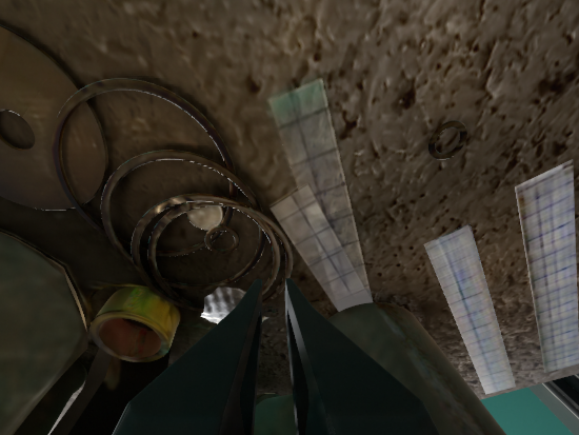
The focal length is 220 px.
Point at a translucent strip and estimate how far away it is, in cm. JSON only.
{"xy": [297, 217], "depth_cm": 13.1}
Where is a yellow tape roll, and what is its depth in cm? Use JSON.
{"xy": [115, 343], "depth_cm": 15.9}
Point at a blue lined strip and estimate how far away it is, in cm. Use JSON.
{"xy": [550, 277], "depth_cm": 15.4}
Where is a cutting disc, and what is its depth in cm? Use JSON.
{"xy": [17, 82], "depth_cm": 9.8}
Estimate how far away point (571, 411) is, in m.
0.351
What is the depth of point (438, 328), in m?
0.183
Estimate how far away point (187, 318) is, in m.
0.174
